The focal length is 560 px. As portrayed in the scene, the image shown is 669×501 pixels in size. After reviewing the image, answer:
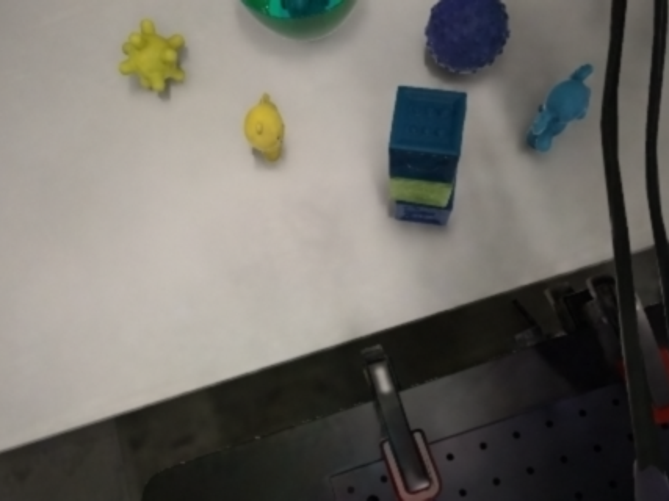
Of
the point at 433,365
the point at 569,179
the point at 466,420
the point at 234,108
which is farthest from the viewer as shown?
the point at 433,365

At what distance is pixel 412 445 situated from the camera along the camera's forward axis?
385mm

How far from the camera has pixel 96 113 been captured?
0.64 m

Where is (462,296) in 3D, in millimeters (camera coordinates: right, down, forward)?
(128, 46, 556)

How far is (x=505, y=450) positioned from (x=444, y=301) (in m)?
0.18

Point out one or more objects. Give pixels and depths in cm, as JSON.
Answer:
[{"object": "dark blue ball", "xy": [475, 47], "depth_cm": 54.9}, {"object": "dark blue block", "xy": [425, 133], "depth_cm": 42.9}, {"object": "light blue toy", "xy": [574, 94], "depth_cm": 50.3}, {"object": "yellow knobbed toy", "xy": [157, 54], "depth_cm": 59.4}]

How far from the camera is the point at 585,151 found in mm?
581

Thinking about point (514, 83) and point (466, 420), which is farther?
point (514, 83)

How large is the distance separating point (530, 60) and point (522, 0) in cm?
7.6

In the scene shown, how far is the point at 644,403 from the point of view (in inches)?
5.68

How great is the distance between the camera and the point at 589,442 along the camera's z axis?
402 millimetres

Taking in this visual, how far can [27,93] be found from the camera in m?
0.66

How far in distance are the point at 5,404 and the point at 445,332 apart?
2.654ft

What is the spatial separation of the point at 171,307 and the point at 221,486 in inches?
8.30

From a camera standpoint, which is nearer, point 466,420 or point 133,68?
point 466,420

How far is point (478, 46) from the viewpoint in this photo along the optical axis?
548mm

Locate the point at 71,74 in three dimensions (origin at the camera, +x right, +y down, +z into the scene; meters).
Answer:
(-0.310, -0.208, 0.658)

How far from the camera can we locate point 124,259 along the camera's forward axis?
23.50 inches
